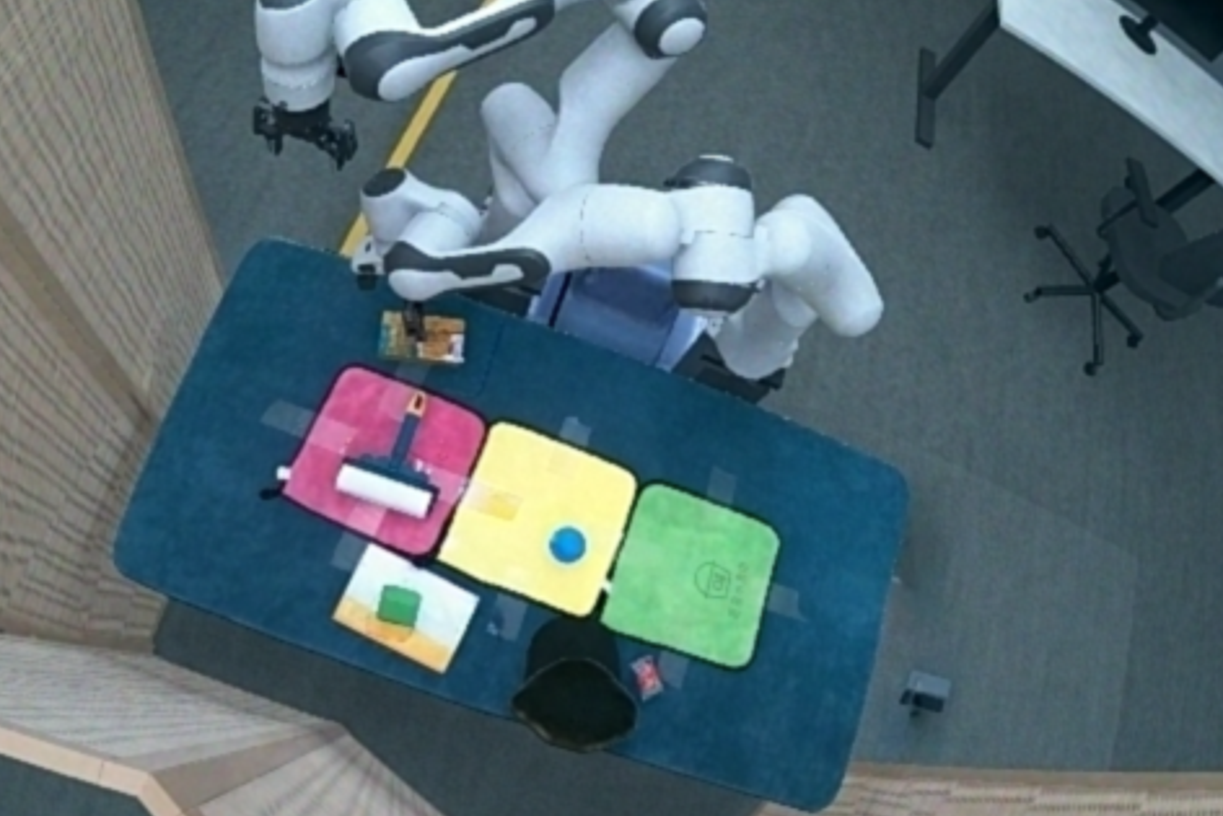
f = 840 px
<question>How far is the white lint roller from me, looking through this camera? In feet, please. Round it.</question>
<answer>5</answer>
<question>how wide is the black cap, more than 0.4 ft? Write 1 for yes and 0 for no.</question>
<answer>1</answer>
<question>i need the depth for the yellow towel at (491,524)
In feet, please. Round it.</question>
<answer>5</answer>
